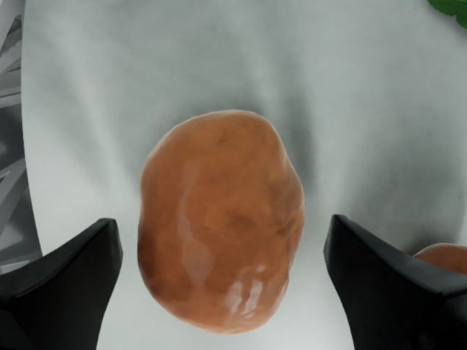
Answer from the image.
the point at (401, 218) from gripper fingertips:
10.3 cm
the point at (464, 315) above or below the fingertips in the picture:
below
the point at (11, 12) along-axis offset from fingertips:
9.0 cm
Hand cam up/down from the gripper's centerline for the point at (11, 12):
up
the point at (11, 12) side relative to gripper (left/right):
left
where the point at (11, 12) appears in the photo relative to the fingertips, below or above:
above
